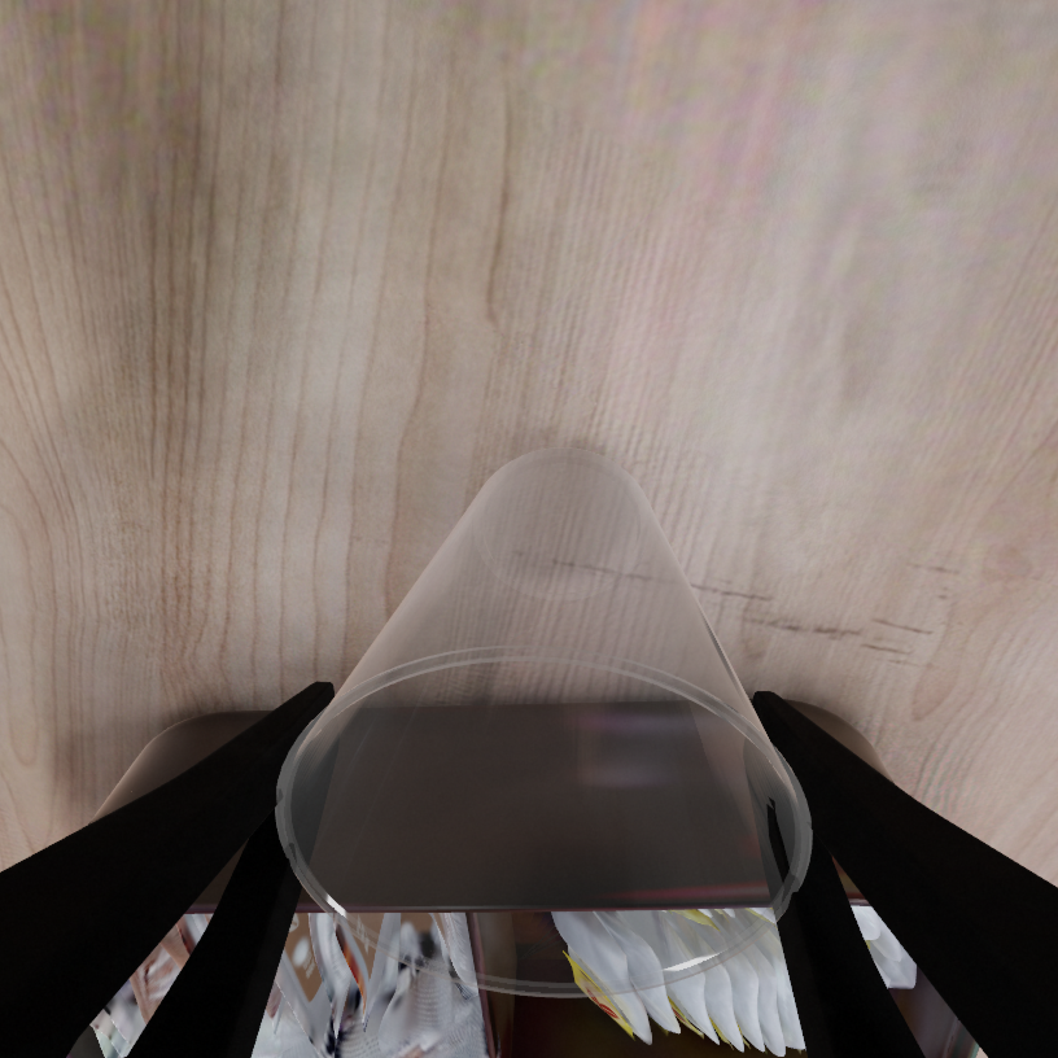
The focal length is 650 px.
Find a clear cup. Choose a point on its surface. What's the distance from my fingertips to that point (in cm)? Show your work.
Where the fingertips would meet: at (539, 717), depth ≈ 11.0 cm
Clear cup: at (603, 814), depth ≈ 12.7 cm
Ahead = object depth - fingertip depth = 12.7 - 11.0 = 1.7 cm
Right of the fingertips ≈ 1.3 cm
Down from the fingertips ≈ 2.6 cm
Total distance = √(ahead² + right² + down²) = √(1.7² + 1.3² + 2.6²) = 3.4 cm
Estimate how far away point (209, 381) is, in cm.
17.0
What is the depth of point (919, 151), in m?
0.144
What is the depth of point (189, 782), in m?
0.076
